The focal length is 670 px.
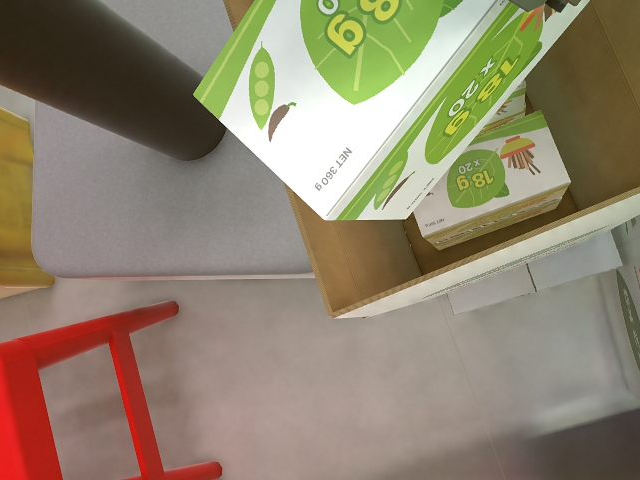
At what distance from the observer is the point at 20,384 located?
0.88 meters

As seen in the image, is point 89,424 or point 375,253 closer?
point 375,253

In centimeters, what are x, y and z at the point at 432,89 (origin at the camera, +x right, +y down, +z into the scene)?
(3.6, -4.8, 21.3)

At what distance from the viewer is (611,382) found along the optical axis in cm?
108.2

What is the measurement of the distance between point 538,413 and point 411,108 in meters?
1.00

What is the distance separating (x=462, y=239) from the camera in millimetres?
762

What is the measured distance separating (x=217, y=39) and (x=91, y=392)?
2.430ft

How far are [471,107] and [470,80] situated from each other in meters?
0.02

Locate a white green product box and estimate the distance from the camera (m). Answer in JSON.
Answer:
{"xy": [516, 219], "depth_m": 0.735}

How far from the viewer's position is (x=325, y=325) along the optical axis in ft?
3.97

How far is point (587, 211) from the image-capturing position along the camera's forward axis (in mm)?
336

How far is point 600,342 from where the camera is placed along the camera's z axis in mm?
1091

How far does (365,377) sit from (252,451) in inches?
9.98

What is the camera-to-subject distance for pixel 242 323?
1251 mm

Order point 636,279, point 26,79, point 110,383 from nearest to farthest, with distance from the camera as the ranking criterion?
point 26,79, point 636,279, point 110,383

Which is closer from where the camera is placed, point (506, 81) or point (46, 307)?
point (506, 81)

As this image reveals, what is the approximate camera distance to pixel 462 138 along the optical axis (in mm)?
281

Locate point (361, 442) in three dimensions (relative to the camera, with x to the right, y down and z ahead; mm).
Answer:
(72, 354, 1176)
